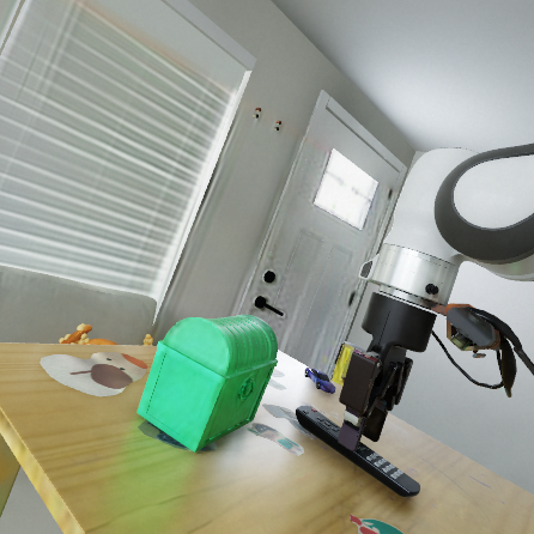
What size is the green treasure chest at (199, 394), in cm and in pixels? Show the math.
Physical size ≈ 12.7 cm
Opposite edges: (179, 441), (233, 316)
Apparent size = √((233 - 179)² + (441 - 316)²) = 136 px
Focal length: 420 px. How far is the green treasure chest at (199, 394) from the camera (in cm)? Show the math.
Depth = focal length × physical size / apparent size = 420 × 12.7 / 136 = 39.2 cm
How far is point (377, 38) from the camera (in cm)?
191.1
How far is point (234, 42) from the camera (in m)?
1.836
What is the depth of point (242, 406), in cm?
43.5
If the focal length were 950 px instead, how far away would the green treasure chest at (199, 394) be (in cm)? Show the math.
Depth = focal length × physical size / apparent size = 950 × 12.7 / 136 = 88.7 cm
